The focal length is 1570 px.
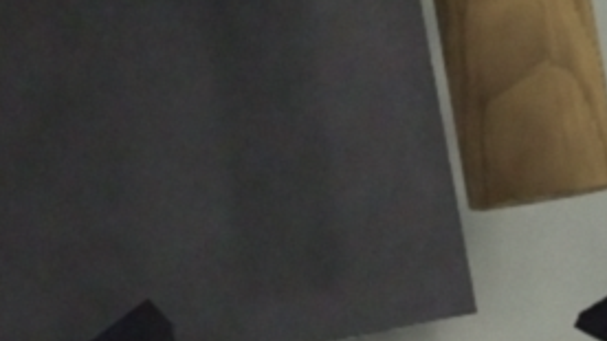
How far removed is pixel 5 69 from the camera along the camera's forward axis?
196mm

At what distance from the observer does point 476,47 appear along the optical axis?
159 millimetres

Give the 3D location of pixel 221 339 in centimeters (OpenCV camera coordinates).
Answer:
(-1.0, 2.2, 20.4)

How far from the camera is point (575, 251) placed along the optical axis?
246mm

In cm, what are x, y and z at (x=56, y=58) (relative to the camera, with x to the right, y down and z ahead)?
(-3.1, -1.4, 20.0)

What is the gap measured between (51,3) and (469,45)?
6.4 centimetres

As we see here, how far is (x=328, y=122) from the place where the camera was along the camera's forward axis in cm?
21.7

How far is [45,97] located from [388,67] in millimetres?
51

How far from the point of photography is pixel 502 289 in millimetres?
239

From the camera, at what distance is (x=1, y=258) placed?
0.193m

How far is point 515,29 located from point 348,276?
6.5 cm

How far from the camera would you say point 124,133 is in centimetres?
20.2

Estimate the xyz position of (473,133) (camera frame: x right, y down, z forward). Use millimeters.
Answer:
(18, -4, 161)

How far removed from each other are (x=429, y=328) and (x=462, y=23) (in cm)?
8.0

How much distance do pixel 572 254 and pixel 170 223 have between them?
0.073 metres

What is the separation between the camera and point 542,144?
0.514 feet

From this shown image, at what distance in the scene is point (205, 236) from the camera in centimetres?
20.5
